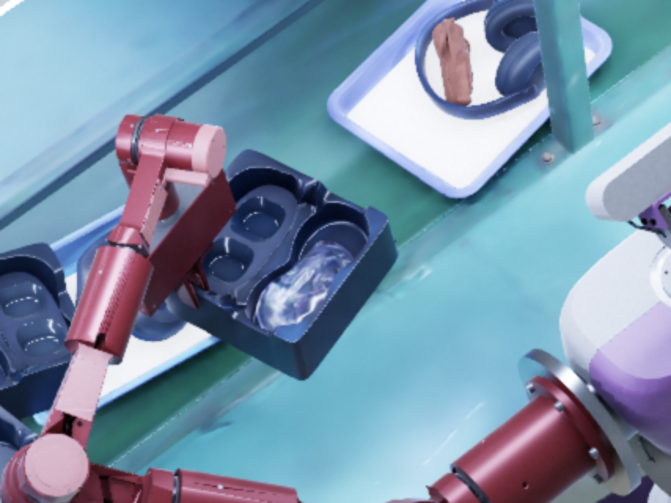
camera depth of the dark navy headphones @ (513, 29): 3.15m.
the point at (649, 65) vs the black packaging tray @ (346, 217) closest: The black packaging tray @ (346, 217).
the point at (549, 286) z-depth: 2.98m.
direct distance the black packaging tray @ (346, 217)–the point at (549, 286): 0.38m.
